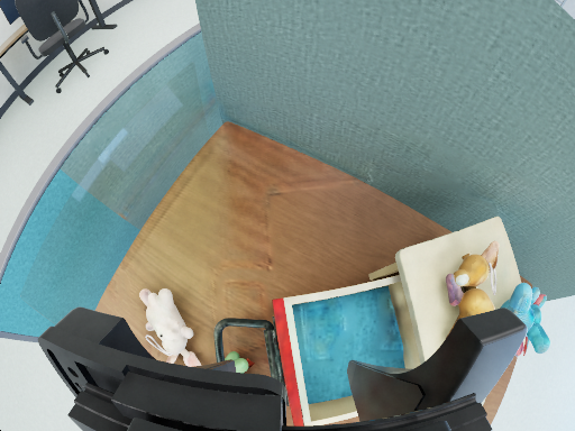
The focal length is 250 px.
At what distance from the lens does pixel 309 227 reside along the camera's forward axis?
0.302 meters

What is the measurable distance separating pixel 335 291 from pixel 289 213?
0.446 feet

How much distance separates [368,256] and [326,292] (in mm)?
121

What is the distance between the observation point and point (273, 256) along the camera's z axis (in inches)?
11.32

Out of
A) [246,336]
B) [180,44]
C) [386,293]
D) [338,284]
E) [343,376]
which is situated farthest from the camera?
[180,44]

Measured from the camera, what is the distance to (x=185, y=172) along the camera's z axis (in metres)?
0.324

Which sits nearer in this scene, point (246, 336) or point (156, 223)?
point (246, 336)

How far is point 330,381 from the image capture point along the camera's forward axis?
0.195 metres

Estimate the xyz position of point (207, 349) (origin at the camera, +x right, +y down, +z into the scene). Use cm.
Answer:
(-9.0, 15.1, 24.4)

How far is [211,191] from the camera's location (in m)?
0.315

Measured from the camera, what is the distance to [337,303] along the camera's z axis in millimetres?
226

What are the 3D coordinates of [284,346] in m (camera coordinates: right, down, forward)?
(-0.002, 0.101, 0.175)

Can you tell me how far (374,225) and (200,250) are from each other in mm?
219

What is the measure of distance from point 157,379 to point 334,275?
0.263 metres

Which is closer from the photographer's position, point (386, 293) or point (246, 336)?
point (386, 293)

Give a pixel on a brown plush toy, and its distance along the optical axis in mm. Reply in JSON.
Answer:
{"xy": [480, 303], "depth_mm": 144}

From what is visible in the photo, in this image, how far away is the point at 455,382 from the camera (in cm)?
4.2

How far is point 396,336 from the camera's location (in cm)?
20.6
